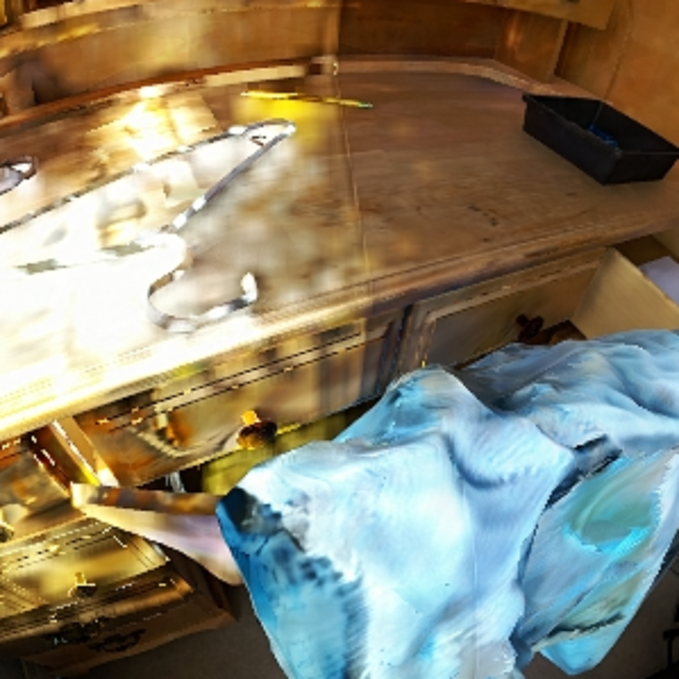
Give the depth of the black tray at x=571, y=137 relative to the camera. about 47.0 centimetres
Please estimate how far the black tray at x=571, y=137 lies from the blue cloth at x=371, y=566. about 52.2 centimetres
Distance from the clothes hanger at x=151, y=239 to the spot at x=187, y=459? about 16.5 centimetres
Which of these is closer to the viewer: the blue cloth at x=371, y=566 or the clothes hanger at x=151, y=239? the blue cloth
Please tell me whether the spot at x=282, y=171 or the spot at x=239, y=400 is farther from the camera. the spot at x=282, y=171
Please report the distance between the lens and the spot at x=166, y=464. about 34.1 centimetres
